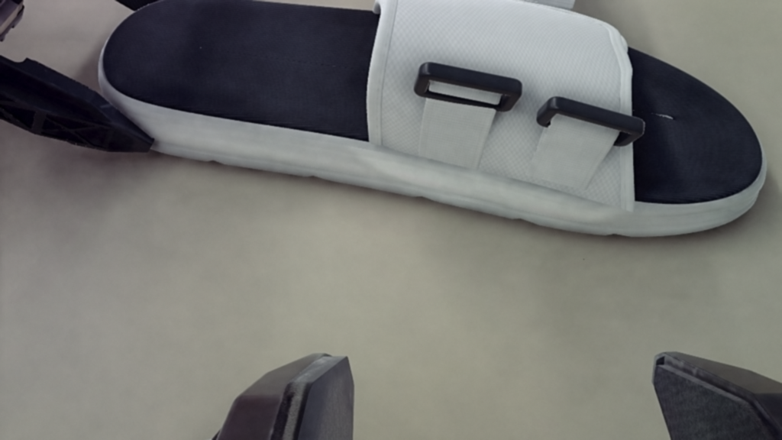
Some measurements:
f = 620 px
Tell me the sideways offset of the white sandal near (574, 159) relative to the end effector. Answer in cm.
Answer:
4.2 right
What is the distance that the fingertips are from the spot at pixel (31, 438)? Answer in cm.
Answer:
15.4
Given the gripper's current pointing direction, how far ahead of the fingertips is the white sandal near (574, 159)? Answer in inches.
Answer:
4.8
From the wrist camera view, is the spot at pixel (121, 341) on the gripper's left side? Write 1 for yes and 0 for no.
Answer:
1
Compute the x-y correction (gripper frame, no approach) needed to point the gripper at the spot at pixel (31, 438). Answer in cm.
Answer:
12.6 left; 6.6 down
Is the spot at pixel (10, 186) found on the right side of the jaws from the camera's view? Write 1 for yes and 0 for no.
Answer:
0
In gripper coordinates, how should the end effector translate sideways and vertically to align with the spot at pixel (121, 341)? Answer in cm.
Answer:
11.0 left; 5.0 down
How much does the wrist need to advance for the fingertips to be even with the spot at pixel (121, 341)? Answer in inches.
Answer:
3.4
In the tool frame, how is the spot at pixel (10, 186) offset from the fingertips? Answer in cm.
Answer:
17.4 left; 1.5 down; 14.1 forward
